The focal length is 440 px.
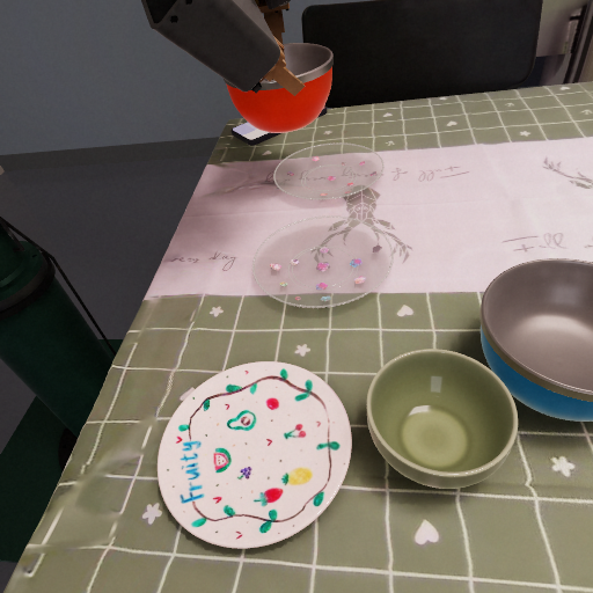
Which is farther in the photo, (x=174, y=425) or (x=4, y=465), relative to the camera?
(x=4, y=465)

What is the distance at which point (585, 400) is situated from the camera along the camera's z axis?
262 mm

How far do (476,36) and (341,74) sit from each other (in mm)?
243

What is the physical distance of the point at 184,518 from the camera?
0.291 metres

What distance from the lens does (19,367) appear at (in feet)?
2.188

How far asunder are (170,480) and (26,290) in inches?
16.64

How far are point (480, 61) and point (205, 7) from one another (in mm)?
683

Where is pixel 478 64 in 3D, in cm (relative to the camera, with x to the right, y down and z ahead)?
(32.9, -41.8, 79.8)

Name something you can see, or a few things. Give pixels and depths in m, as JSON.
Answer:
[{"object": "green bowl", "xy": [422, 414], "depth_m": 0.327}, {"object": "white painted plate", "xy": [263, 483], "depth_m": 0.308}, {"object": "clear plate", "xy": [334, 257], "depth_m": 0.473}]

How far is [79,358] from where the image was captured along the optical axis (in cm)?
70.8

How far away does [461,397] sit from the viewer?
0.321 m

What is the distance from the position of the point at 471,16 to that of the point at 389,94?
17.9 cm

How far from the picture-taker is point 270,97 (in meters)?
0.457

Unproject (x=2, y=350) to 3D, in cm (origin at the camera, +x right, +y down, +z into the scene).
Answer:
(-42.3, 7.8, 63.8)

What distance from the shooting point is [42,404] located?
1.007m

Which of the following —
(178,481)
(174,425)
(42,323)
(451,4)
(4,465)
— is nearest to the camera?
(178,481)

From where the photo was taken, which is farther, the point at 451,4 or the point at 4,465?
the point at 4,465

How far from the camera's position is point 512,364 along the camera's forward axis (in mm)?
283
